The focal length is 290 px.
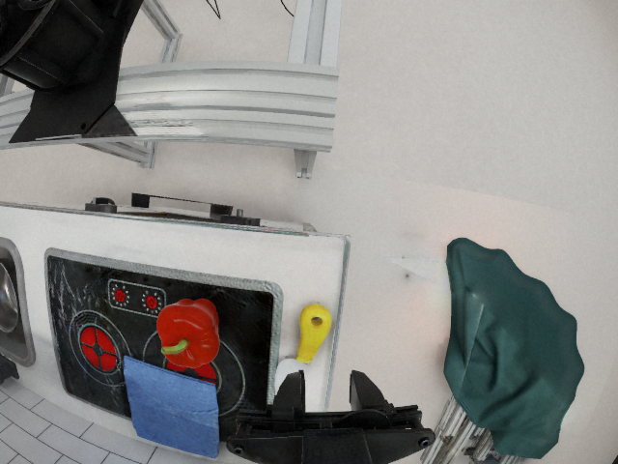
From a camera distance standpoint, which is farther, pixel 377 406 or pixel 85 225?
pixel 85 225

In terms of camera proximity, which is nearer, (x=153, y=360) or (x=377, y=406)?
(x=377, y=406)

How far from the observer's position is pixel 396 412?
12.9cm

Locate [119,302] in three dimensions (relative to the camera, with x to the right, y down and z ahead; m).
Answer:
(-0.183, 0.068, 0.235)

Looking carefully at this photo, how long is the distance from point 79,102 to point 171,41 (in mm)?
757

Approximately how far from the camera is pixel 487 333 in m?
0.679

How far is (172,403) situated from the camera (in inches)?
9.33

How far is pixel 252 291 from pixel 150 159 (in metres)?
0.671

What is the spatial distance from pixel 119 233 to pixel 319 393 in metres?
0.244

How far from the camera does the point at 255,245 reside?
9.44 inches

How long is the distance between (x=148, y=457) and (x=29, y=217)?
31.1 cm

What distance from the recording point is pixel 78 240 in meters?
0.235

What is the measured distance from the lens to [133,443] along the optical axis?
0.241 metres

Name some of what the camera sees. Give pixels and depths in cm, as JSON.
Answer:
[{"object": "blue cloth", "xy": [195, 431], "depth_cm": 24.0}, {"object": "dark green sheet", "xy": [523, 383], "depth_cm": 70.9}, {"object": "red capsicum", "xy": [192, 342], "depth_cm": 18.5}]

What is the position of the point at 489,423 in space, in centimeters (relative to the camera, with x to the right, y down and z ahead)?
(61.6, 65.6, 71.1)

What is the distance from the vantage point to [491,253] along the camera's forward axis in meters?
0.766

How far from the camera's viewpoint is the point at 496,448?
732mm
